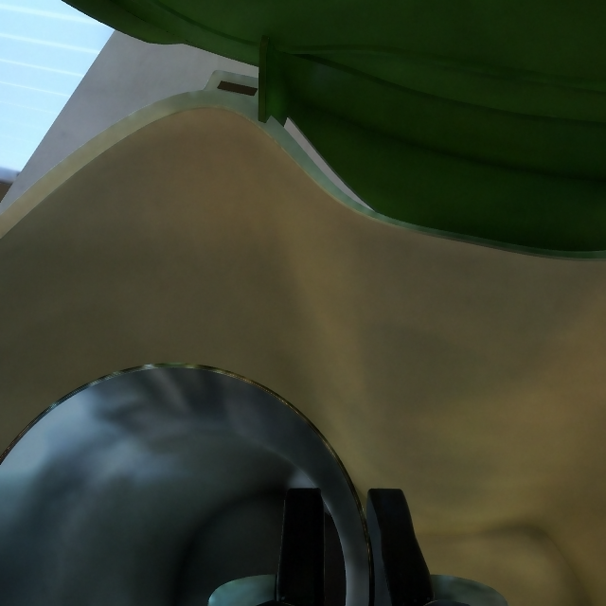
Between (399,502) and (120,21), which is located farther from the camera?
(120,21)

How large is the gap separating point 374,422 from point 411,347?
69 millimetres

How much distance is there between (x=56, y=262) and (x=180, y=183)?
0.04 m

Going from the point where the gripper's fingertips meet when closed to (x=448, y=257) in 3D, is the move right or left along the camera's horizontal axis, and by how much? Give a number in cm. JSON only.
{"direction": "right", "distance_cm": 2.5}

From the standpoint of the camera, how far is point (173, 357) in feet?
0.81

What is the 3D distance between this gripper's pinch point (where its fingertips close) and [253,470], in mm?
117

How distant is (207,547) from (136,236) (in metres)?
0.14

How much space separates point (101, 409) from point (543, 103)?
0.11m

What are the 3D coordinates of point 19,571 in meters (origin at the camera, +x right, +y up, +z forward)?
(-0.060, -0.057, 0.148)

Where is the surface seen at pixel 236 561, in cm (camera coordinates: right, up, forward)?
(-2.7, -10.4, 27.8)

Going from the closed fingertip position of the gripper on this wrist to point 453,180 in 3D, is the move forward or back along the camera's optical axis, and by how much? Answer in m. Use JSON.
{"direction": "forward", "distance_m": 0.021}

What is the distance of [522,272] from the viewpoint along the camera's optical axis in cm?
15.4

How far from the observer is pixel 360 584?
131 mm

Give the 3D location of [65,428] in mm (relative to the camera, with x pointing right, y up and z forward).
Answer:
(-51, -27, 149)

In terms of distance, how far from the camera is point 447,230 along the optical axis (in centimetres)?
16.0

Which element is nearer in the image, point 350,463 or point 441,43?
point 441,43

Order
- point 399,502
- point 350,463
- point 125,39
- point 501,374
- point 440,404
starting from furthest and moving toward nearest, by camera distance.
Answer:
1. point 125,39
2. point 350,463
3. point 440,404
4. point 501,374
5. point 399,502

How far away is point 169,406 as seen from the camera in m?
0.16

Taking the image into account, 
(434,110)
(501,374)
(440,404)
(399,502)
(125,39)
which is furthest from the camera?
(125,39)

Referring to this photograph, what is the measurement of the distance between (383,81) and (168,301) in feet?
0.35

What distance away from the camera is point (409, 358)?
205 mm

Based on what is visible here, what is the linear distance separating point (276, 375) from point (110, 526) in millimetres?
106

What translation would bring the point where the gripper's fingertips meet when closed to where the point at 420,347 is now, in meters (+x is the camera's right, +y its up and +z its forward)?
(0.025, 0.034, 0.052)

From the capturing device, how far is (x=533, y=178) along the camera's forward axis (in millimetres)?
163

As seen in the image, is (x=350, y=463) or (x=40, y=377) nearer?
(x=40, y=377)

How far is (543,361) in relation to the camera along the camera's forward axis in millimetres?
183

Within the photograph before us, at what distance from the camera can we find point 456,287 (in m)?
0.17
